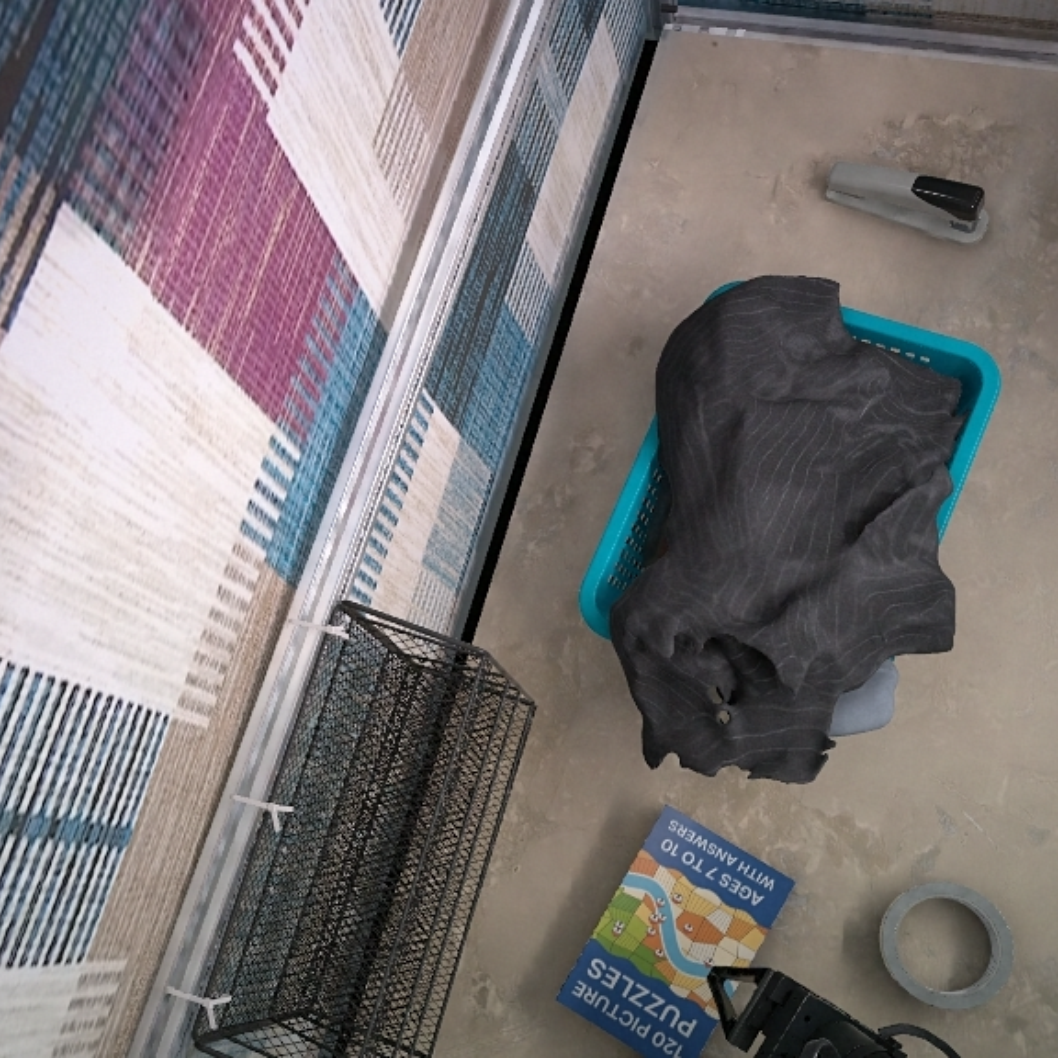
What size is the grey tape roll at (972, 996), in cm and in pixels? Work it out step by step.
Actual size ≈ 9.9 cm
Edge pixels: (946, 881), (946, 1008)
Size in pixels = 1008 - 881 = 127 px
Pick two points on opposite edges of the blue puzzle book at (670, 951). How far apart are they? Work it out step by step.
Actual size ≈ 19.4 cm
Edge pixels: (620, 1039), (732, 843)
Size in pixels = √((732 - 620)² + (1039 - 843)²) = 226 px
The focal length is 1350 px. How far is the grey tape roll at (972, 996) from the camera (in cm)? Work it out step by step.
Distance from the camera = focal length · actual size / size in pixels = 1350 · 9.9 / 127 = 105.2 cm
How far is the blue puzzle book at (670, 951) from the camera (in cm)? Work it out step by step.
Distance from the camera = focal length · actual size / size in pixels = 1350 · 19.4 / 226 = 115.9 cm
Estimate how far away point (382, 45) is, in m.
0.902
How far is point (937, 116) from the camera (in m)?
1.336
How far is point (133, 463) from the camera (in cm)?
73.0
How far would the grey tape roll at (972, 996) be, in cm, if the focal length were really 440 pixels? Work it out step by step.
Distance from the camera = focal length · actual size / size in pixels = 440 · 9.9 / 127 = 34.3 cm
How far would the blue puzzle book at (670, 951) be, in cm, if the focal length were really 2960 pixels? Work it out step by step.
Distance from the camera = focal length · actual size / size in pixels = 2960 · 19.4 / 226 = 254.1 cm
